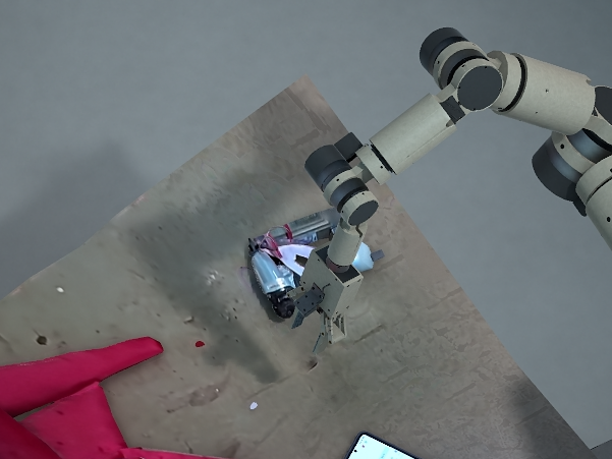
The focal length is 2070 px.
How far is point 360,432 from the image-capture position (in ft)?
10.969

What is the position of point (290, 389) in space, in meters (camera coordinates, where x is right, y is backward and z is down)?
(-0.025, -3.392, 0.262)

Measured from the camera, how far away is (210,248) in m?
3.524

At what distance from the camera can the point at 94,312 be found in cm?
344.9

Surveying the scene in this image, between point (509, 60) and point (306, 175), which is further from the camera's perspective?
point (306, 175)

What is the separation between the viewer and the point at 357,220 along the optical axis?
305.4 centimetres

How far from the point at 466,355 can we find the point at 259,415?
1.195 ft

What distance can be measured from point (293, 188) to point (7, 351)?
22.66 inches

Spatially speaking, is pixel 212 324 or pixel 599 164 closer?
pixel 599 164

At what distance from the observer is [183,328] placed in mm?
3442

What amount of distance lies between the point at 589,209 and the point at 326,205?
20.99 inches

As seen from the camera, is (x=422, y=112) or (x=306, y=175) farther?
(x=306, y=175)

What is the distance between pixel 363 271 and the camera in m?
3.515

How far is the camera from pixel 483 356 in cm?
344.0

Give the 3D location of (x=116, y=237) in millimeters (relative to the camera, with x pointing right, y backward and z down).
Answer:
(-323, -3527, 14)

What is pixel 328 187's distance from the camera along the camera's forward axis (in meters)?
3.047

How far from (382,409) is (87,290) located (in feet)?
1.760

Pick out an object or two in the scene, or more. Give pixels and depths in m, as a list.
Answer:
- long red fabric scrap [23, 379]: 3.362 m
